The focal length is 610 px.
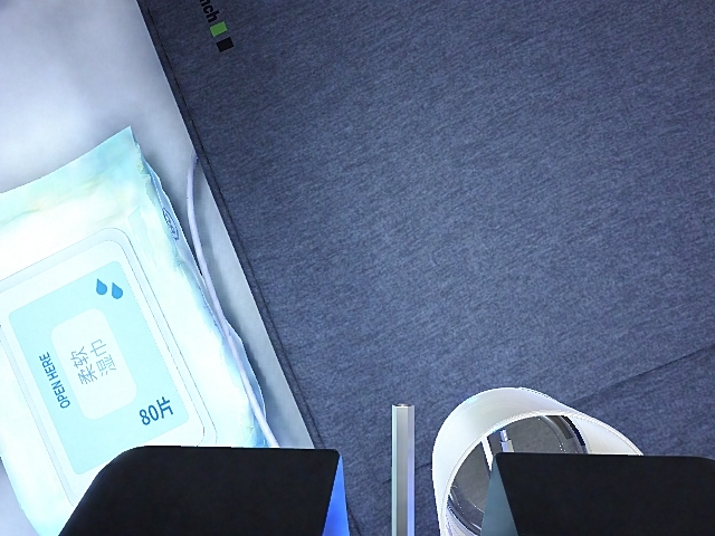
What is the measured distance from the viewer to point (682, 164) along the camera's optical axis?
305 mm

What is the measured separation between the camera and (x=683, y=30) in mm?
307

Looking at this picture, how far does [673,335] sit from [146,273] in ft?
0.843

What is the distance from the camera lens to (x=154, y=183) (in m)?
0.313

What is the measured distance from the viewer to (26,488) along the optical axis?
286 millimetres

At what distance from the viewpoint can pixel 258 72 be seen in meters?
0.316

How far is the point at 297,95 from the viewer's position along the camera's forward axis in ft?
1.032

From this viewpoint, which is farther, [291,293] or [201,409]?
[291,293]

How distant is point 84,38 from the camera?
354 mm

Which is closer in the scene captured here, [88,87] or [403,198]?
[403,198]

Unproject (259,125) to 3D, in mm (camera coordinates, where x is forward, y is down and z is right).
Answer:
(315, -73, -50)

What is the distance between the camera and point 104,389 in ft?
0.942

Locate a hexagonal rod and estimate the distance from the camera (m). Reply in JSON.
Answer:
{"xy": [403, 481], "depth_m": 0.150}

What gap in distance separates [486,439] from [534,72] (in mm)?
186

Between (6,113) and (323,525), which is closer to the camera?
(323,525)

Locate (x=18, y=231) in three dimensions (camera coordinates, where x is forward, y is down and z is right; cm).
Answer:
(30.0, -1.8, -16.6)

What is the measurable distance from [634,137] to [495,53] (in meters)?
0.082

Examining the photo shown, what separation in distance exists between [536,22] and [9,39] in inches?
11.70
